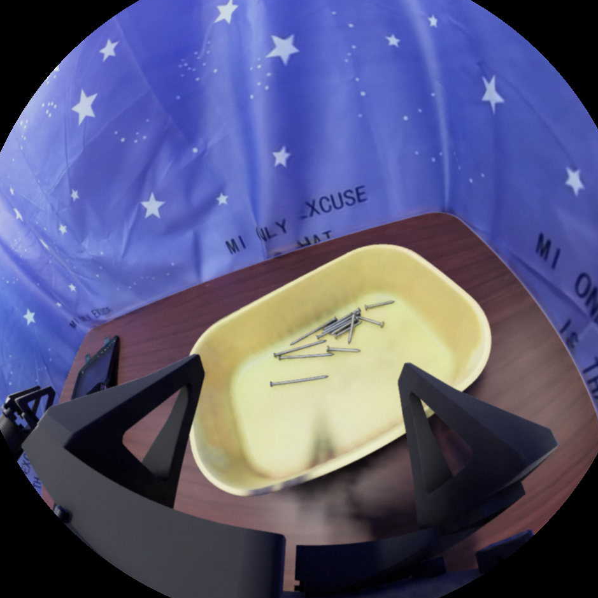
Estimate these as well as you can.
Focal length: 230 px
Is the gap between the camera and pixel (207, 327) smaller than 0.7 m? yes
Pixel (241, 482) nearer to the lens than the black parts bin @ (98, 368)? yes
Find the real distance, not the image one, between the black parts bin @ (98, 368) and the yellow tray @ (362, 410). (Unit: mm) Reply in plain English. The yellow tray @ (362, 410) lies at a distance from the black parts bin @ (98, 368) of about 527 mm.
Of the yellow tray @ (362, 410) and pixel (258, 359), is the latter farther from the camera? yes
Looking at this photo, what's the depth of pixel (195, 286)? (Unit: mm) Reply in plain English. From the lens, pixel (195, 286) is about 425 mm away.
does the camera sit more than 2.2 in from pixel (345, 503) yes
